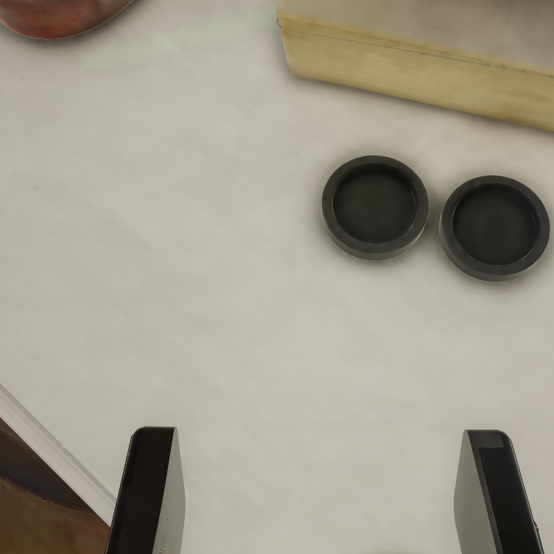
I'd like the distance from the camera to pixel (531, 22).
A. 0.233 m B. 0.088 m C. 0.144 m D. 0.054 m
Answer:
A.
By how much does the camera's distance to pixel (44, 491) exceed its distance to pixel (89, 225)?
A. 0.081 m B. 0.359 m C. 0.757 m D. 0.170 m
Answer:
B.
I'd like the distance from the camera to pixel (446, 96).
A. 0.252 m B. 0.491 m C. 1.876 m D. 0.960 m
Answer:
A.
the depth at pixel (313, 487)?
A. 0.222 m B. 0.124 m C. 0.070 m D. 0.039 m
Answer:
A.
Give an estimate of the distance between pixel (313, 487) and pixel (213, 451).
A. 0.029 m B. 0.015 m
Answer:
A.
Quick check: how far is pixel (44, 491) from pixel (89, 225)?
A. 0.414 m B. 0.086 m C. 0.906 m D. 0.189 m
Answer:
A.
Work out how far pixel (213, 451) is from the camera's viewpoint.
A. 0.126 m B. 0.226 m
Answer:
B.
